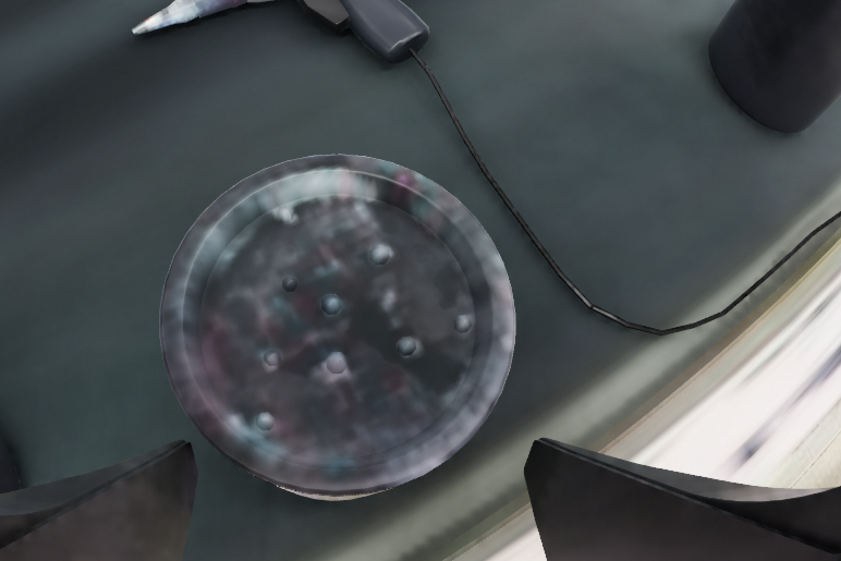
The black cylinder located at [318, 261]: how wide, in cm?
My estimate is 7.1 centimetres.
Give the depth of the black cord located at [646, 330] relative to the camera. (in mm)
I'd say 222 millimetres.
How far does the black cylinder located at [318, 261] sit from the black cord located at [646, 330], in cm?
15.3 centimetres
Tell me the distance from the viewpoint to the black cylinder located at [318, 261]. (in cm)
Approximately 13.3 centimetres.
